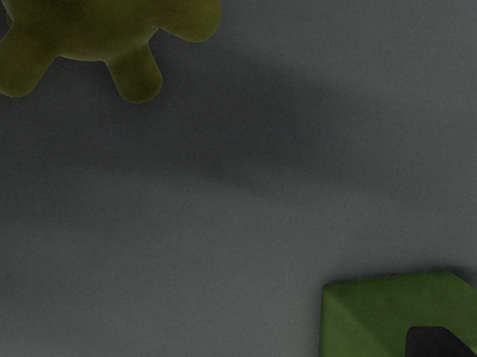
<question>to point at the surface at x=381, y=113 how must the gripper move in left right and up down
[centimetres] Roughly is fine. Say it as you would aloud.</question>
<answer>Right eight centimetres and up four centimetres</answer>
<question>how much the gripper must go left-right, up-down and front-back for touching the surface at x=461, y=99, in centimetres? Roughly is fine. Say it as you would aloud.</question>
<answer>Right eleven centimetres, up five centimetres and forward twelve centimetres</answer>
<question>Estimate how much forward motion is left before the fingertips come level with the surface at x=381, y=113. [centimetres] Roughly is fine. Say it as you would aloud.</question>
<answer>Eleven centimetres</answer>
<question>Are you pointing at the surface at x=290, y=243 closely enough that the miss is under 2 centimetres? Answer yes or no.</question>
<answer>No</answer>
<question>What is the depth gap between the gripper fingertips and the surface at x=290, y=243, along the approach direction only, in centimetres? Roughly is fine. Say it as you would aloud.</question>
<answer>Eleven centimetres</answer>
